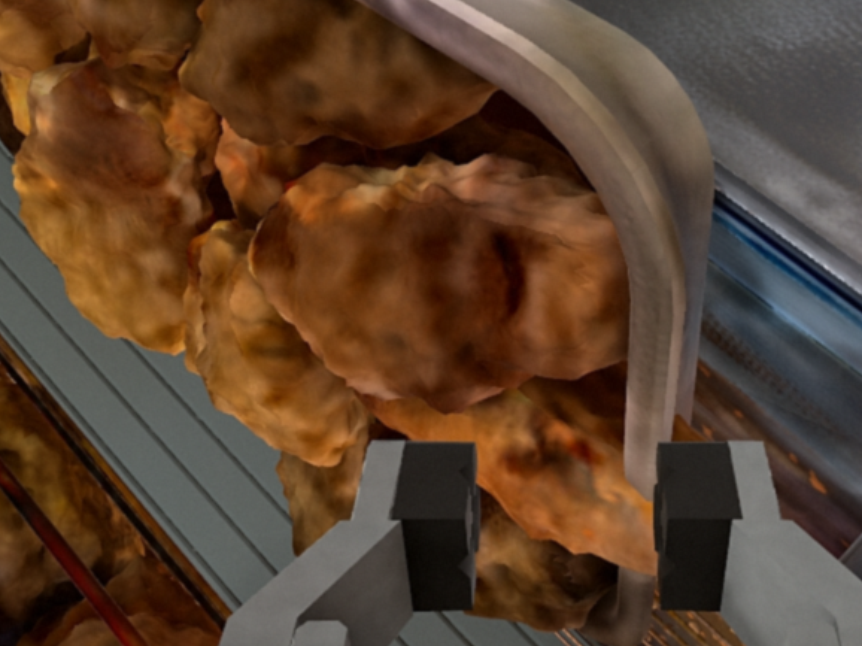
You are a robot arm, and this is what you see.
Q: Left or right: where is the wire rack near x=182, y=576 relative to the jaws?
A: left
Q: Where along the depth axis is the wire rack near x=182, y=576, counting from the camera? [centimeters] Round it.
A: approximately 28 centimetres
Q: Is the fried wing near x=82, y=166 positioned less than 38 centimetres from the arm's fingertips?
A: yes
